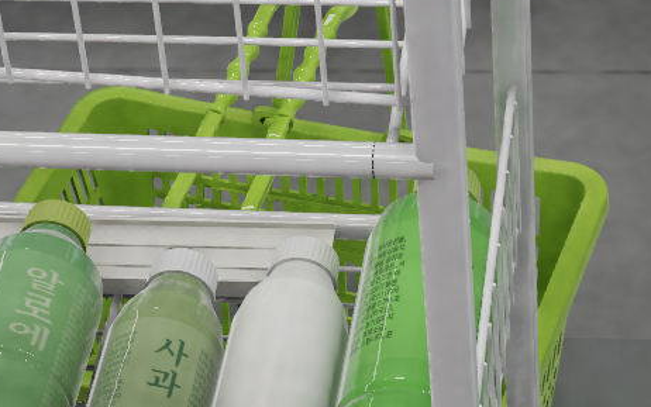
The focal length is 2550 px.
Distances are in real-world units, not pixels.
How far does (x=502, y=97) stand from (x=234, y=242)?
0.496 ft

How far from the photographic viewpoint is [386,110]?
1.870 m

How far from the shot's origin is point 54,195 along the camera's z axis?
1.567 metres

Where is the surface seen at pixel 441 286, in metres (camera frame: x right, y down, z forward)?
(0.040, 0.029, 0.884)

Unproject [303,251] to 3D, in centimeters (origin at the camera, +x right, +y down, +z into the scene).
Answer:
(-1.0, 2.2, 114.7)

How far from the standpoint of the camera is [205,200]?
64.29 inches

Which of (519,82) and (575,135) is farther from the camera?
(575,135)

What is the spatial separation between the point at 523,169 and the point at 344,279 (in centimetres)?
46.7

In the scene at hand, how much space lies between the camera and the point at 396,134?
2.815 feet

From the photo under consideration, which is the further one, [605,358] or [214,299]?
[605,358]

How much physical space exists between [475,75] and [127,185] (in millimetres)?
353

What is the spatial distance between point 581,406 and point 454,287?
0.768m

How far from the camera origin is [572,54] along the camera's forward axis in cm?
190.4

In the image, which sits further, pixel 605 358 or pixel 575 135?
pixel 575 135

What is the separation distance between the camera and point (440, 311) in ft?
2.928

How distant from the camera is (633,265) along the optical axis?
1.730 metres

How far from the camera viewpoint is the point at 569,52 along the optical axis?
190.5 centimetres
